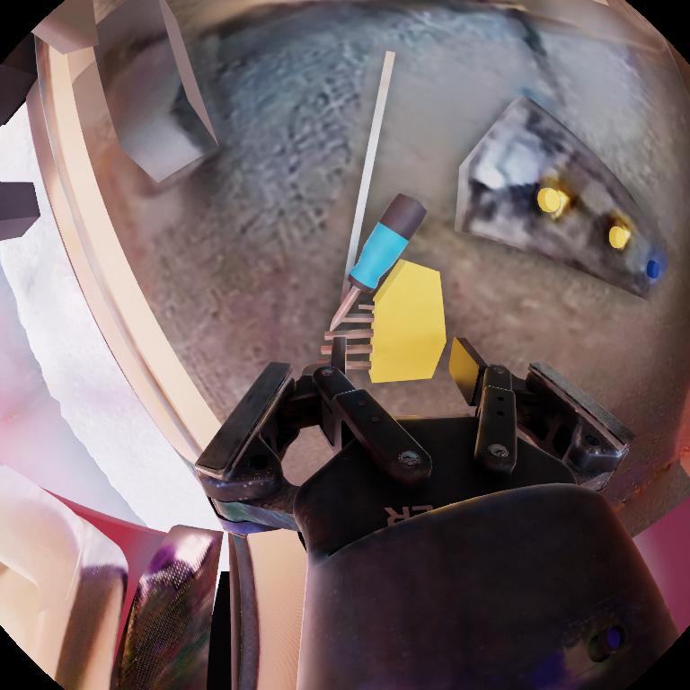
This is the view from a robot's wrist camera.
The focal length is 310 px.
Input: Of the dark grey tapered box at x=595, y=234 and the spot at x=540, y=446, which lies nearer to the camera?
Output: Out of the dark grey tapered box at x=595, y=234 and the spot at x=540, y=446, closest to the camera is the spot at x=540, y=446.
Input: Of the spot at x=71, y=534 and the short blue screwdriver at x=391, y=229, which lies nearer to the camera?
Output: Out of the spot at x=71, y=534 and the short blue screwdriver at x=391, y=229, closest to the camera is the short blue screwdriver at x=391, y=229.
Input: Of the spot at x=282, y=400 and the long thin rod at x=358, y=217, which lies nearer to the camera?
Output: Out of the spot at x=282, y=400 and the long thin rod at x=358, y=217, closest to the camera is the spot at x=282, y=400.
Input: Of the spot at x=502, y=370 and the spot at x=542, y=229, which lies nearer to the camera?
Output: Out of the spot at x=502, y=370 and the spot at x=542, y=229, closest to the camera is the spot at x=502, y=370.
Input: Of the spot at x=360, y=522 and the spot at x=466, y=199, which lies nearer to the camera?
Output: Out of the spot at x=360, y=522 and the spot at x=466, y=199, closest to the camera is the spot at x=360, y=522.
